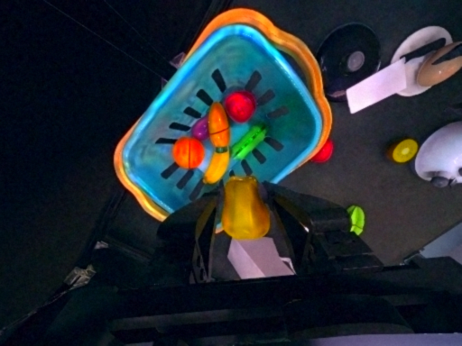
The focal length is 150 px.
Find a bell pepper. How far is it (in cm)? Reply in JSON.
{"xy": [242, 204], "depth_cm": 13.4}
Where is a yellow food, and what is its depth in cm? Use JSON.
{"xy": [218, 162], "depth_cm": 28.6}
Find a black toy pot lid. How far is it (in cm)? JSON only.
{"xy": [338, 58], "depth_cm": 24.6}
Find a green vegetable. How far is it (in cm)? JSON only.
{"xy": [240, 154], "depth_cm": 29.1}
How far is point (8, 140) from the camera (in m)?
0.111
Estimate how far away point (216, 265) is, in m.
0.429
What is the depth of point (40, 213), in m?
0.180
